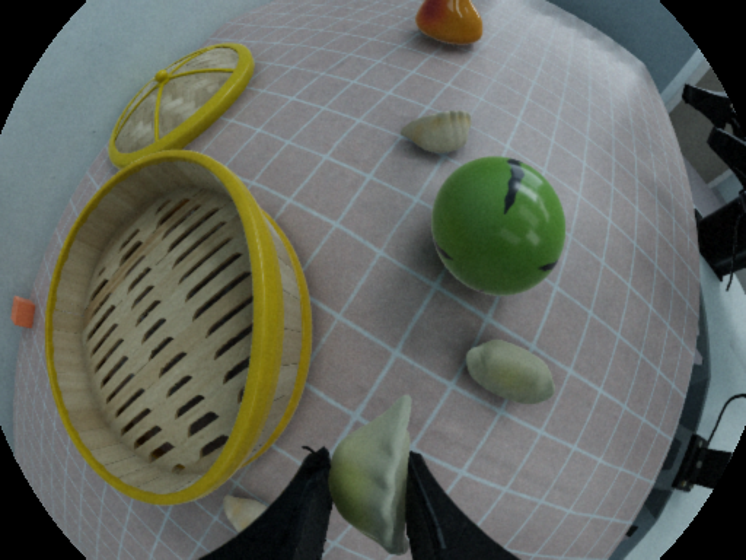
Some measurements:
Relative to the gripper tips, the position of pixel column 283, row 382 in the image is higher.
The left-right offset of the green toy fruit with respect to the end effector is 0.048 m right.
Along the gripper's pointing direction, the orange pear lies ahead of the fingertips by 0.162 m.
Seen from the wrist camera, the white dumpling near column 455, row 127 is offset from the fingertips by 0.061 m right.
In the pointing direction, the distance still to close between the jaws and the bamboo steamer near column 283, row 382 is 0.047 m.
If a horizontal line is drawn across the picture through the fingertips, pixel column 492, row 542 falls below it.
